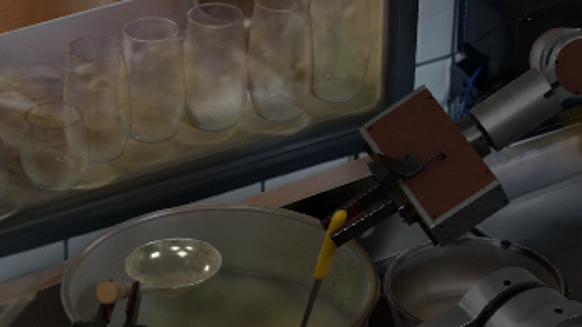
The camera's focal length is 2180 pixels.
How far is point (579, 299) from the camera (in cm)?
176.1
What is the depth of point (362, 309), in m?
2.525
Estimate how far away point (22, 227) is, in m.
2.787
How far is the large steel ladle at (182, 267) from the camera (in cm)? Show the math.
True size ≈ 10.8 cm
Opposite edges: (125, 267), (220, 267)
Size in pixels = 220 - 125 = 95 px
Depth = focal length × true size / size in pixels = 2180 × 10.8 / 95 = 247.8 cm
